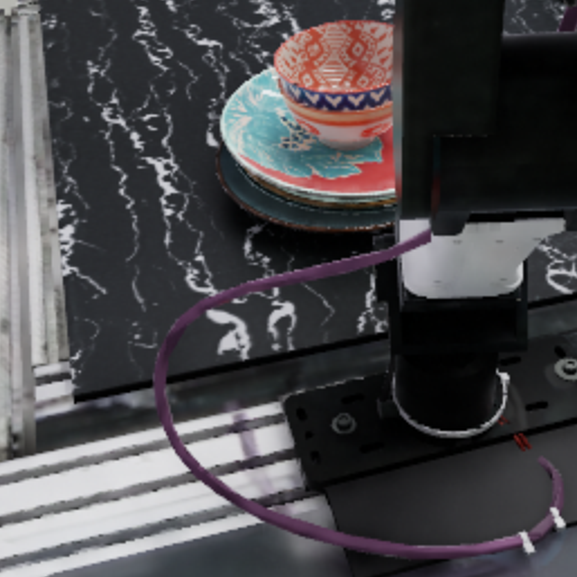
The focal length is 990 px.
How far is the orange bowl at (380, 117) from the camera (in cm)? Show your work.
Actual size ~ 7.8 cm
Opposite edges: (289, 110), (385, 130)
Size in pixels = sqrt((385 - 289)**2 + (130 - 110)**2) = 98 px
Depth = focal length * actual size / size in pixels = 990 * 7.8 / 98 = 78.8 cm
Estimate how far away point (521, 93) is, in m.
0.316
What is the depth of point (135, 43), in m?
1.078
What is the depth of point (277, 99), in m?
0.887
